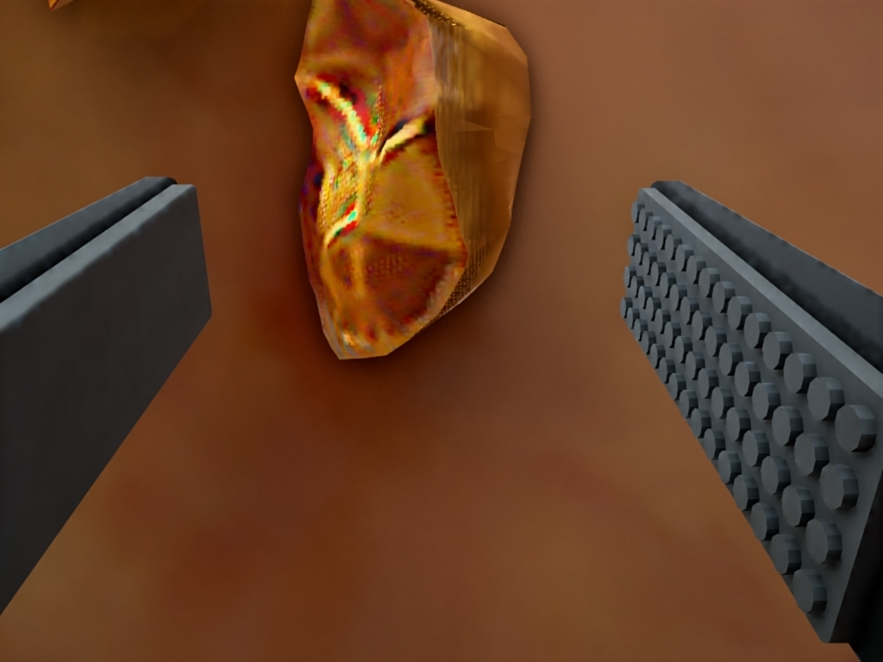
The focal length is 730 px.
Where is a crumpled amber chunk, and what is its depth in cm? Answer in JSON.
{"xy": [453, 106], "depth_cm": 17.2}
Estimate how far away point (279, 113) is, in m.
0.205
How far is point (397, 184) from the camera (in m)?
0.172
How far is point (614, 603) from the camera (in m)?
0.226
